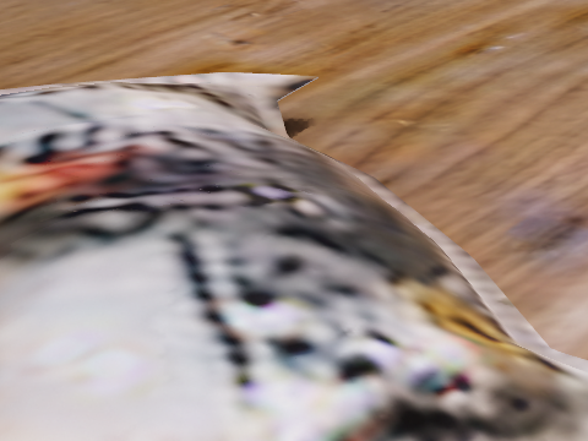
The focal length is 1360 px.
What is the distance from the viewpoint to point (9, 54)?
35.4 centimetres

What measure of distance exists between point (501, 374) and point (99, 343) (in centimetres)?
5.5

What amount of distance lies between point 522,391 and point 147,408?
5.1 centimetres

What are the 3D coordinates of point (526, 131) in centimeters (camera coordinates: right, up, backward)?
(5.4, 2.1, -31.8)

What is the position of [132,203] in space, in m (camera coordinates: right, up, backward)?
(-0.025, 0.003, -0.211)

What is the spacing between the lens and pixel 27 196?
0.730 feet

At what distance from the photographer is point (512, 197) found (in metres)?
0.282

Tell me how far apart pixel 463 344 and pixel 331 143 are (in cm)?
12.2

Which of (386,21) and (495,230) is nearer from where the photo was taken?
(495,230)

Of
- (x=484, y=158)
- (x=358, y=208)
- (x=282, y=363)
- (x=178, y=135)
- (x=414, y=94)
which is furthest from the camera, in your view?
(x=414, y=94)

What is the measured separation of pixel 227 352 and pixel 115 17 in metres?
0.227

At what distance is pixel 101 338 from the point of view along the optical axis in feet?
0.600

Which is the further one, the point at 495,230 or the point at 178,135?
the point at 495,230

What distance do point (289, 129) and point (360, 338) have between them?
0.439 ft

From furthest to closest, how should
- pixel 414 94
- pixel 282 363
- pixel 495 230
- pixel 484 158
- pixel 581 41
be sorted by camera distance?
pixel 581 41 > pixel 414 94 > pixel 484 158 > pixel 495 230 > pixel 282 363

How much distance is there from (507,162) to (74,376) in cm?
14.9

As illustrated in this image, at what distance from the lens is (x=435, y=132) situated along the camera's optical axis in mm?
315

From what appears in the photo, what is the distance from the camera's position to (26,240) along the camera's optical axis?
8.09 inches

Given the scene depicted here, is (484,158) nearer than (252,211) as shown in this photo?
No

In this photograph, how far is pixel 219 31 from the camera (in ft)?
1.251

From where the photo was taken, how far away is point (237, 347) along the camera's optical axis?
0.591 feet

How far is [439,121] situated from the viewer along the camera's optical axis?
322mm

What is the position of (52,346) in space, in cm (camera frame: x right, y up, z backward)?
(-3.3, -1.7, -18.4)
